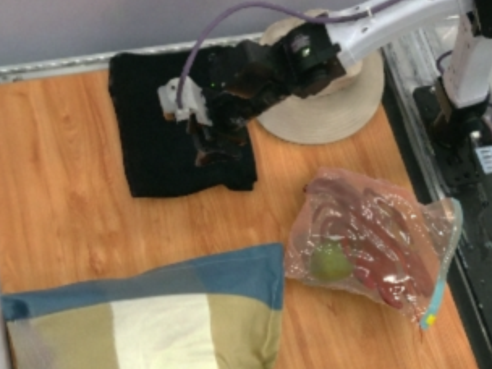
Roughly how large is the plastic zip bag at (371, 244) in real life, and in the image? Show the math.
True size ≈ 24.7 cm
Edge pixels: (294, 222), (449, 267)
Size in the image = sqrt((449 - 294)^2 + (267 - 222)^2) = 161 px
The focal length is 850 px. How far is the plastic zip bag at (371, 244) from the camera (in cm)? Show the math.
Depth = focal length * true size / size in the image = 850 * 24.7 / 161 = 130.4 cm
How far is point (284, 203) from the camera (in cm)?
142.7
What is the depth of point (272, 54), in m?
1.142
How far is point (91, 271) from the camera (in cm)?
134.5
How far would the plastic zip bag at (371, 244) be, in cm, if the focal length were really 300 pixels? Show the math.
Depth = focal length * true size / size in the image = 300 * 24.7 / 161 = 46.0 cm
